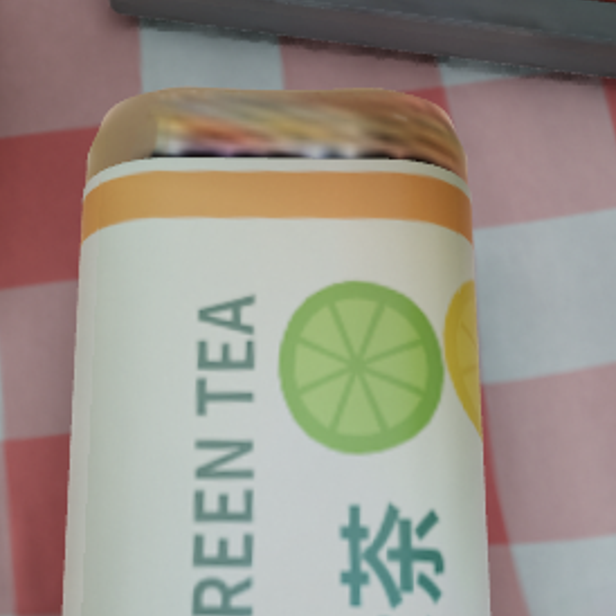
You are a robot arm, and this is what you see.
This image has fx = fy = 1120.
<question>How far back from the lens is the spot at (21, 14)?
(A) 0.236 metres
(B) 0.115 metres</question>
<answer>A</answer>
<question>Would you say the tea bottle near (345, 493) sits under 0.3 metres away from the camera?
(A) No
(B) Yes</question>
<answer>B</answer>
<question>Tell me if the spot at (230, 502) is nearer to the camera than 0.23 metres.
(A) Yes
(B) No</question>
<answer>A</answer>
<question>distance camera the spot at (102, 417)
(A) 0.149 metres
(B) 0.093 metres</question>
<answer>A</answer>
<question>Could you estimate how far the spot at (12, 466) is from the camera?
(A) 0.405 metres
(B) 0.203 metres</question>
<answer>B</answer>
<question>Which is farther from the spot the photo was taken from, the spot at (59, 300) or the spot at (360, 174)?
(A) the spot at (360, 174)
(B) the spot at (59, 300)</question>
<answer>B</answer>
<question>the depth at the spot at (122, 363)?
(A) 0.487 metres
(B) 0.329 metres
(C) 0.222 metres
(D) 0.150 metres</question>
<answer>D</answer>
